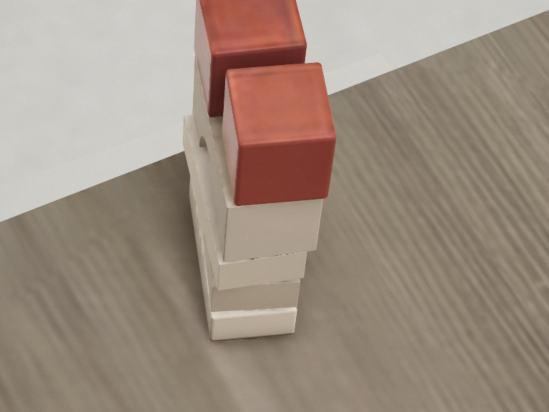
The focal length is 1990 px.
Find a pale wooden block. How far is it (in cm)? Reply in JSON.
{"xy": [202, 184], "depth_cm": 63.8}
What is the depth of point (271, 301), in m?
0.645
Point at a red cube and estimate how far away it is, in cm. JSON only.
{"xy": [272, 139], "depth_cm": 57.3}
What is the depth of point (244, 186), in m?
0.588
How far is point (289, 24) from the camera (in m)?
0.598
